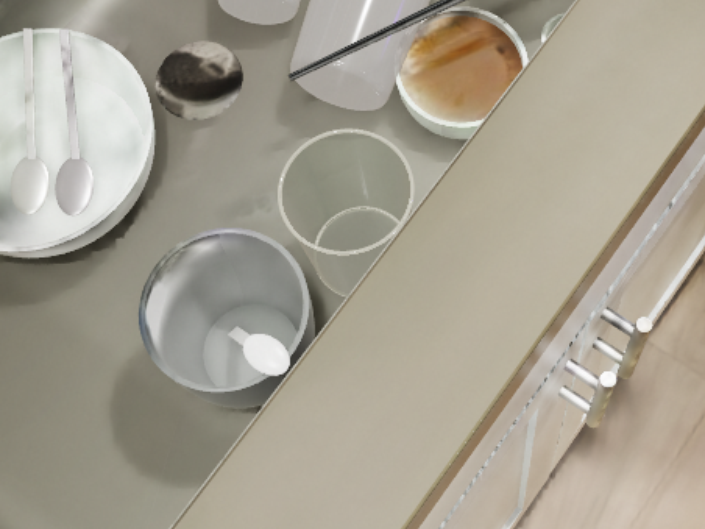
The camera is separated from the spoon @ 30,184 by 35.1 inches.
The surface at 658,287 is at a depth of 50.4 inches.
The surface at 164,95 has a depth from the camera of 36.1 inches.
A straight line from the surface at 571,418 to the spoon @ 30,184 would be 23.3 inches long.
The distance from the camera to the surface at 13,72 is 35.7 inches.
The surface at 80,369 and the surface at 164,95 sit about 8.6 inches from each other.
